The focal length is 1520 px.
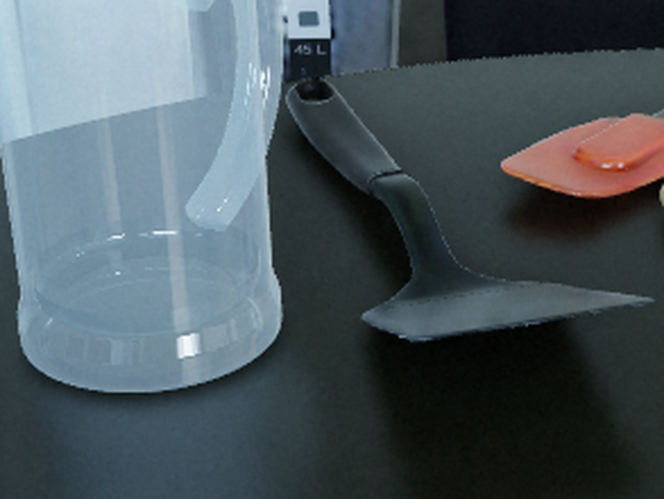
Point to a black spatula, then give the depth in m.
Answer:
[443, 307], 0.536 m

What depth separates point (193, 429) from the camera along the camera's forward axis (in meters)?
0.493

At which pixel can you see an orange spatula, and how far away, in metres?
(662, 148), 0.672 metres

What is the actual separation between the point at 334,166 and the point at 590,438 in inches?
9.36

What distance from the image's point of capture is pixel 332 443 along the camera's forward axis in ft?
1.581

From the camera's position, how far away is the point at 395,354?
53.2 cm

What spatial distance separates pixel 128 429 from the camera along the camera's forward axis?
49.4cm

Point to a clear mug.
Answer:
[112, 51]

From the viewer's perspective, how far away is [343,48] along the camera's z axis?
78.98 inches

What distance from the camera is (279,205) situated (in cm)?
65.3

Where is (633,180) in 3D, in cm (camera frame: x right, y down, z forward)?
(12.8, -2.9, 64.4)

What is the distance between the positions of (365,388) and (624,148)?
211 mm

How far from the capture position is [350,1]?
6.471ft

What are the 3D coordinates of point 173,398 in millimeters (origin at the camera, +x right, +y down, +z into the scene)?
(-53, 50, 511)

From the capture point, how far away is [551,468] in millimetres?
464

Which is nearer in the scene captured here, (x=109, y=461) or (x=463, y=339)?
(x=109, y=461)

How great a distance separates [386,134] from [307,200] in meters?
0.083

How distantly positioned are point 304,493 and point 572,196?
24.2 centimetres
